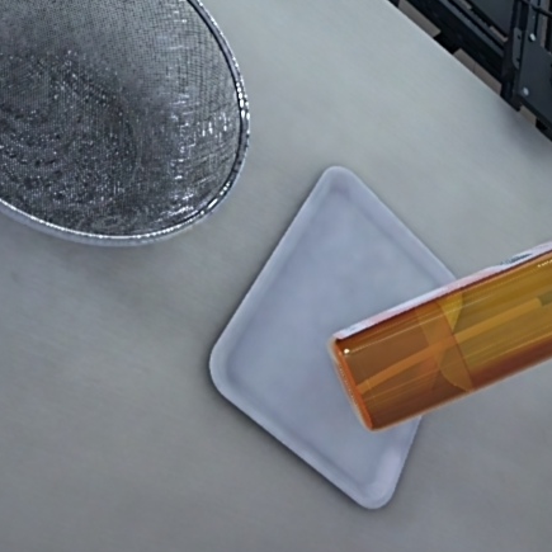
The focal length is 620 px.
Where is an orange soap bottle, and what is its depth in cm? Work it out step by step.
Position in the image: (547, 321)
Opposite edges: (471, 275), (514, 375)
Size in pixels = √((514 - 471)² + (375 - 275)²) = 109 px
Real size ≈ 7.8 cm
Depth = focal length · real size / size in pixels = 620 · 7.8 / 109 = 44.4 cm
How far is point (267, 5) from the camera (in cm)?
59.2
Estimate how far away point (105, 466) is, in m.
0.40
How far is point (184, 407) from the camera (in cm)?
43.6
